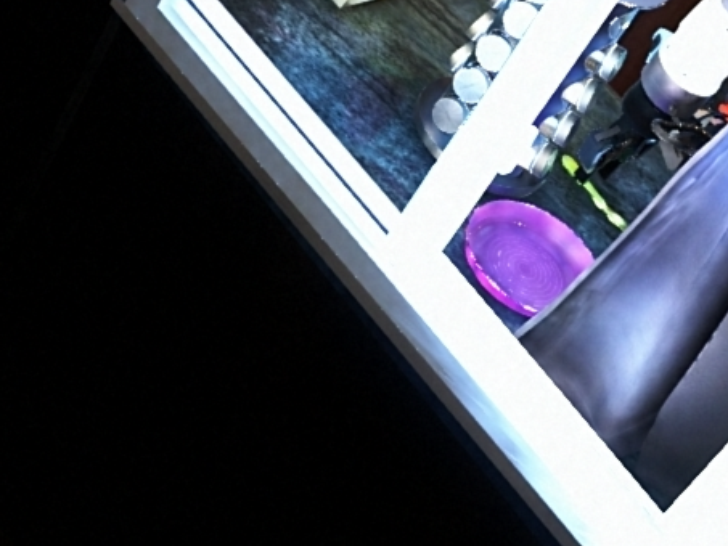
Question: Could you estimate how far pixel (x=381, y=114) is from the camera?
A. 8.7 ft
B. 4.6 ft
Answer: A.

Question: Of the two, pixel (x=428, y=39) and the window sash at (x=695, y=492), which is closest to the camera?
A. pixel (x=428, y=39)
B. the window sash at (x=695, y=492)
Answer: B.

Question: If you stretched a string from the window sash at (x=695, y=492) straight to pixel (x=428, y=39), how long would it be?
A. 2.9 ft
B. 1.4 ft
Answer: A.

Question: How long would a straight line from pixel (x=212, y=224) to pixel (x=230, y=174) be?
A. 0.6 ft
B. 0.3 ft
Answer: B.

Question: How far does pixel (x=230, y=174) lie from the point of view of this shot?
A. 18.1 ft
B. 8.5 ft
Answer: B.

